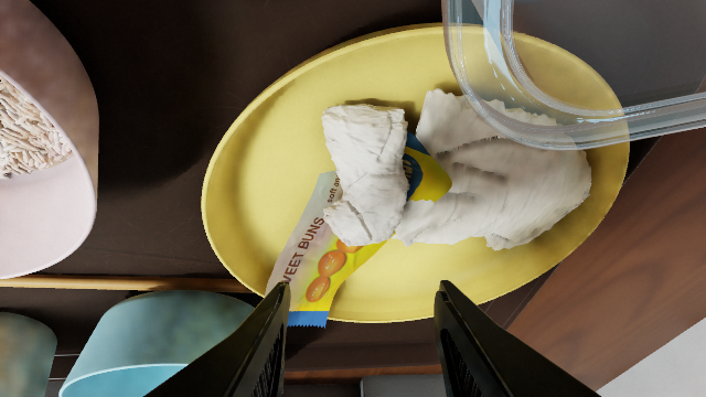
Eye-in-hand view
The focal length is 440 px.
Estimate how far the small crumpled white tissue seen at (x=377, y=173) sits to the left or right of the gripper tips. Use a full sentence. The left-right offset of the small crumpled white tissue seen at (x=377, y=173) with respect to the end effector is 9 mm right.
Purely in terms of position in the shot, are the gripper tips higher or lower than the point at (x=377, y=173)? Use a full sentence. The gripper tips are lower in the shot.
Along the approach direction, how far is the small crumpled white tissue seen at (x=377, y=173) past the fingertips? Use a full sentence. The approach depth from the fingertips to the small crumpled white tissue seen at (x=377, y=173) is about 56 mm.
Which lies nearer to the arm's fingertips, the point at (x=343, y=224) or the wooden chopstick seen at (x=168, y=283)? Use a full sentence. Between the point at (x=343, y=224) and the wooden chopstick seen at (x=168, y=283), the closer to the fingers is the point at (x=343, y=224).
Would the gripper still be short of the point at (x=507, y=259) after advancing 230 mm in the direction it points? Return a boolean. False
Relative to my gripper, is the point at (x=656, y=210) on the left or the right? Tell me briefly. The point at (x=656, y=210) lies to the gripper's right.
